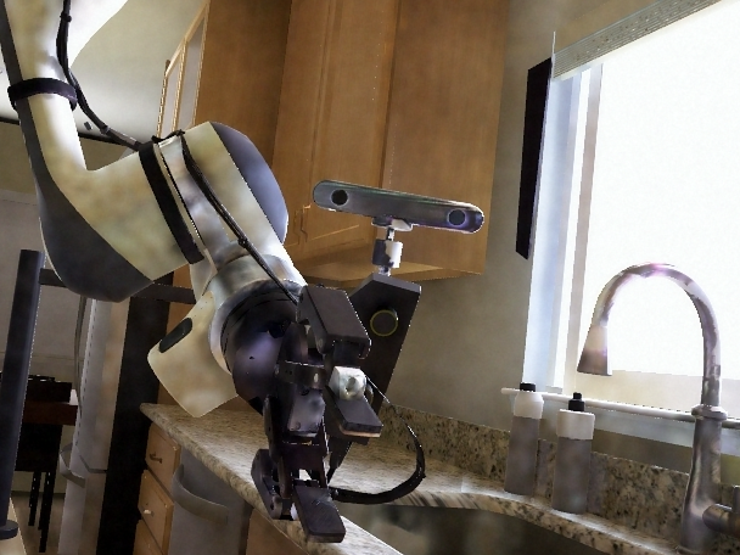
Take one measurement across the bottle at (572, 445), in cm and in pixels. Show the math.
True span ≈ 21.4 cm
Edge pixels: (566, 513), (578, 393)
Span in the image = sqrt((578 - 566)^2 + (513 - 393)^2) = 121 px
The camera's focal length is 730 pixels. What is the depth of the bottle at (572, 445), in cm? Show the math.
Distance from the camera = focal length * true span / span in the image = 730 * 21.4 / 121 = 129.1 cm
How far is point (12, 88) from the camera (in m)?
0.555
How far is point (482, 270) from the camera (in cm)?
178.3
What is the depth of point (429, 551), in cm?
134.2
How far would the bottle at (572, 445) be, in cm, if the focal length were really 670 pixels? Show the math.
Distance from the camera = focal length * true span / span in the image = 670 * 21.4 / 121 = 118.5 cm
